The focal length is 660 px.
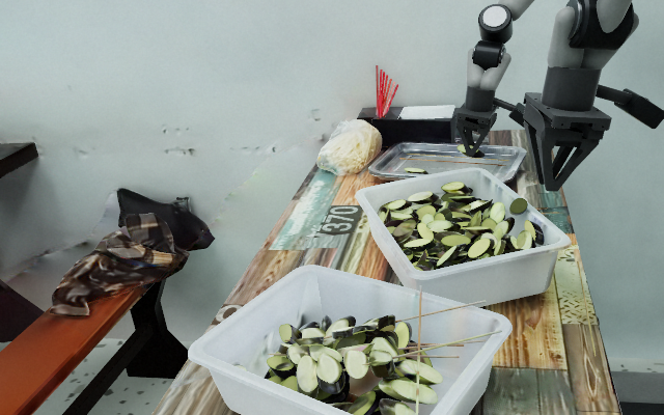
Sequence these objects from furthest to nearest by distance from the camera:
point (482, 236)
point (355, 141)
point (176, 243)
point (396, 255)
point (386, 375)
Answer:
point (176, 243)
point (355, 141)
point (482, 236)
point (396, 255)
point (386, 375)

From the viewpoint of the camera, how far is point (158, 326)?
1928 millimetres

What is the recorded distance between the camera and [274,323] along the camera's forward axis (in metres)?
0.882

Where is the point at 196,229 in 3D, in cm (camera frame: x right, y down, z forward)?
(-39.5, 6.5, 192.2)

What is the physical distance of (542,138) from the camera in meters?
0.729

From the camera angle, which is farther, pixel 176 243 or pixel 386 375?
pixel 176 243

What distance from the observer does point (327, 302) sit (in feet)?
3.026

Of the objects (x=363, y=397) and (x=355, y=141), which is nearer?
(x=363, y=397)

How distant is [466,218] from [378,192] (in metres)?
0.163

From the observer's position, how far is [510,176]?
131.3cm

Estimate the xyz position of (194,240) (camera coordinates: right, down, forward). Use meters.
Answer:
(-0.395, 0.094, 1.891)

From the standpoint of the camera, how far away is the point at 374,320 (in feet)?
2.741

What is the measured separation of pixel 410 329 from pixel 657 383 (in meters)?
0.981

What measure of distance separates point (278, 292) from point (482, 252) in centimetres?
30.8

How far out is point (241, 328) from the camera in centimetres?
83.3

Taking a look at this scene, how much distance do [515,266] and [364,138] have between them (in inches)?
25.78

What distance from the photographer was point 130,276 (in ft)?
5.643
